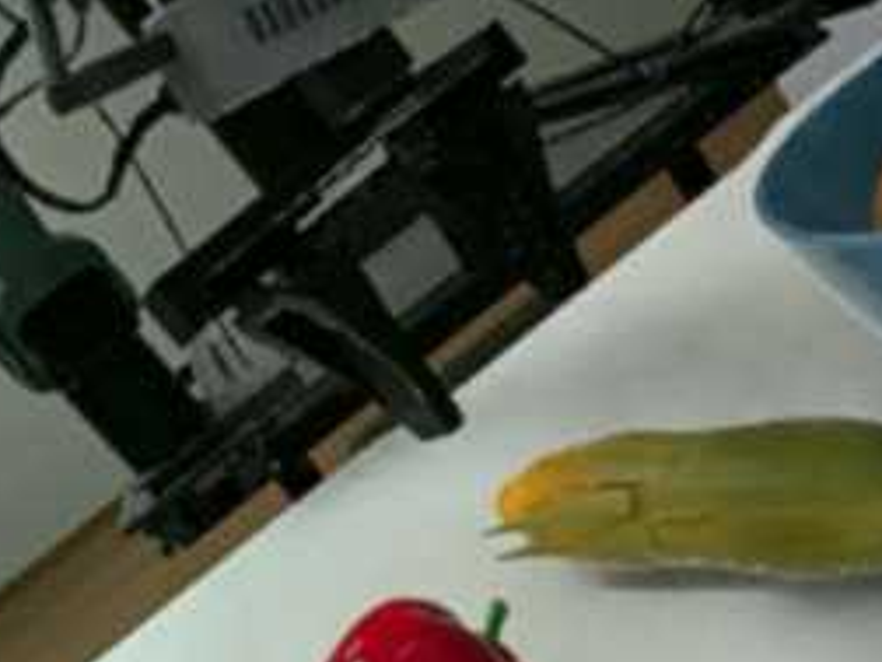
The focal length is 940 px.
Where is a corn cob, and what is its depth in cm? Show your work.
Pixel: (778, 492)
Endpoints: (743, 423), (743, 570)
Size in pixels = 570 - 423 = 147 px
Physical size ≈ 4.6 cm
Distance from the camera = focal length × physical size / size in pixels = 940 × 4.6 / 147 = 29.4 cm
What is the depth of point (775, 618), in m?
0.30
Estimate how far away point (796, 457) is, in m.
0.28
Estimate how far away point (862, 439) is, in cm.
27.1
